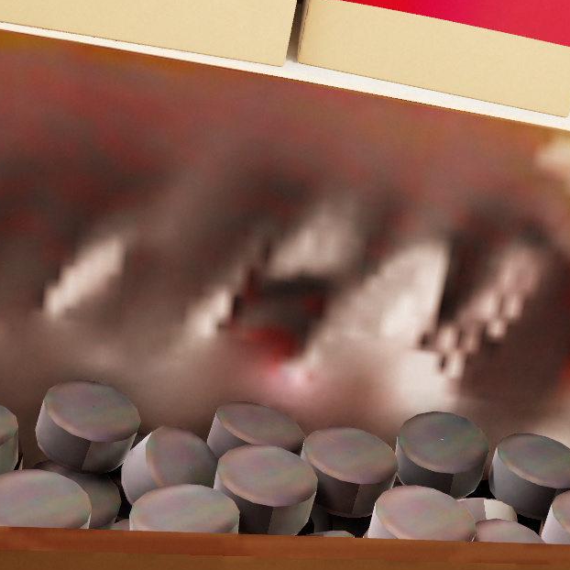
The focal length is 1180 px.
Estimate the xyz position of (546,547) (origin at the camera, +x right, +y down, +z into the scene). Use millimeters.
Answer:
(41, 42, 185)

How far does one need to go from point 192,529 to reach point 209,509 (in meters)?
0.013

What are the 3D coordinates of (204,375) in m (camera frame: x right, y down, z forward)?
(-0.030, 0.034, 0.440)

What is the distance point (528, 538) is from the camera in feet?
1.281

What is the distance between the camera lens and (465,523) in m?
0.388

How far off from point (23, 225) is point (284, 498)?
12.8cm

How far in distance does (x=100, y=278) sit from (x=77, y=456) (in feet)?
0.207

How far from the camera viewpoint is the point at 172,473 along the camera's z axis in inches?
15.60

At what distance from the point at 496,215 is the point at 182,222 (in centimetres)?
11.4

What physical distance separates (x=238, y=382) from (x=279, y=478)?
0.201 feet

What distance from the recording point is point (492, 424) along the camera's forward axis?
46.8cm

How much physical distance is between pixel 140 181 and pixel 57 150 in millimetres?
30

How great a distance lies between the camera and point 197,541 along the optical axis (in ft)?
0.571

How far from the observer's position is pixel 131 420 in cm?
41.5

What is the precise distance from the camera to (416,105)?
16.26 inches

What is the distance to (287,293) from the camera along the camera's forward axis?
432 mm

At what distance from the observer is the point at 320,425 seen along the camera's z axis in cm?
45.6

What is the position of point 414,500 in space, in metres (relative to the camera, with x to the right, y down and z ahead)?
(0.044, 0.073, 0.394)
